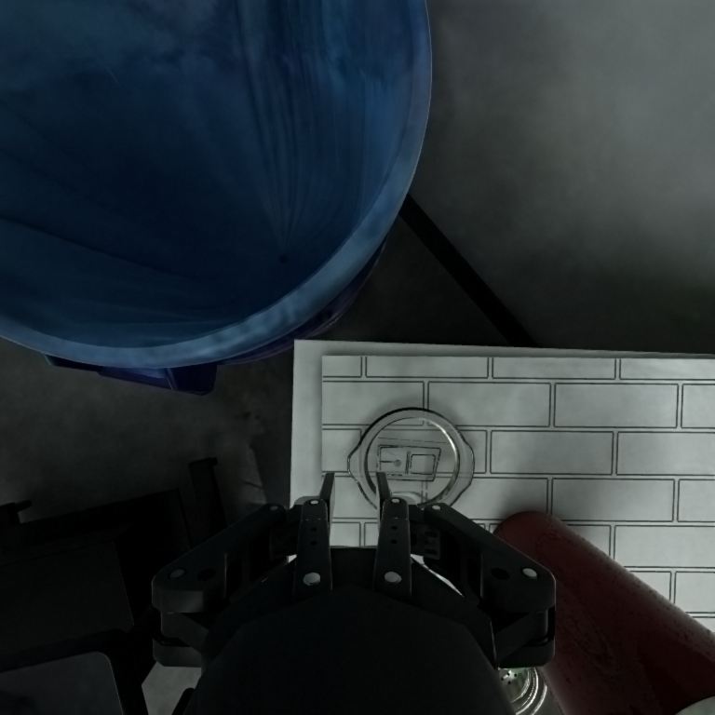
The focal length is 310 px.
The distance from the surface at x=607, y=535 to the surface at x=535, y=500 is 0.06 m.
The distance from the surface at x=59, y=550 to the surface at x=231, y=444 is 0.51 m.
The distance from the surface at x=613, y=390 to the surface at x=174, y=536 is 1.27 m.
